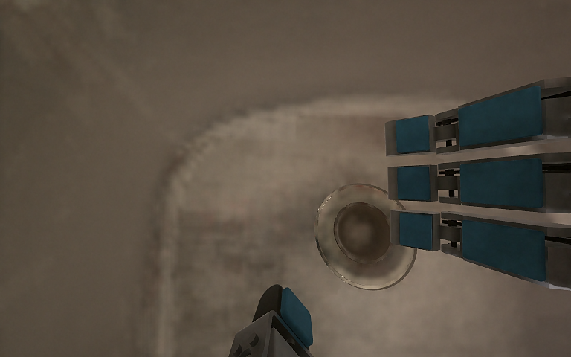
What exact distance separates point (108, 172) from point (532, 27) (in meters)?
0.345

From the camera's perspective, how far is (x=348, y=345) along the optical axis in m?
0.157

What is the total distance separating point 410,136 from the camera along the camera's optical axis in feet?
0.435

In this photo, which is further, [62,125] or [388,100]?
[388,100]

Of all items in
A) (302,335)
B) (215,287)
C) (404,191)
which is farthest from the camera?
(215,287)

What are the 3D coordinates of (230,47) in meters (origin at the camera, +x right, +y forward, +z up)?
(-0.043, 0.158, 0.103)

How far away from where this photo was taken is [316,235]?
192 mm

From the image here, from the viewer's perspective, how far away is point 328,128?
0.224 metres

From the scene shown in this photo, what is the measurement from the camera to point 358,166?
213 mm

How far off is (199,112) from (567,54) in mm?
322

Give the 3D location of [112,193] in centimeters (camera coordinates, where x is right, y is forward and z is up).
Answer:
(-12.1, 14.0, -1.0)

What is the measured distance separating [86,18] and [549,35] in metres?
0.327

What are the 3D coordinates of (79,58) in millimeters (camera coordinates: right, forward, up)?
(-111, 108, 65)

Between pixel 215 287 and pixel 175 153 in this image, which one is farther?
pixel 175 153

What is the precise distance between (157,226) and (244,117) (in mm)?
133

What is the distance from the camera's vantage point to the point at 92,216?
125 millimetres

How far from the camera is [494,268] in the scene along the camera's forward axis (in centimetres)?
10.4

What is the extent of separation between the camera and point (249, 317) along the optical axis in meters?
0.160

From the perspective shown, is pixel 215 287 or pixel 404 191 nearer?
pixel 404 191

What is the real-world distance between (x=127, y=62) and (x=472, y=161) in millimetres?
217

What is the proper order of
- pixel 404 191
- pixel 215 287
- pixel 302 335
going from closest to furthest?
pixel 302 335, pixel 404 191, pixel 215 287

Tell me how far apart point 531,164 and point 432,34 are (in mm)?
147

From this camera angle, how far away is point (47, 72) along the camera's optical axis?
0.099m
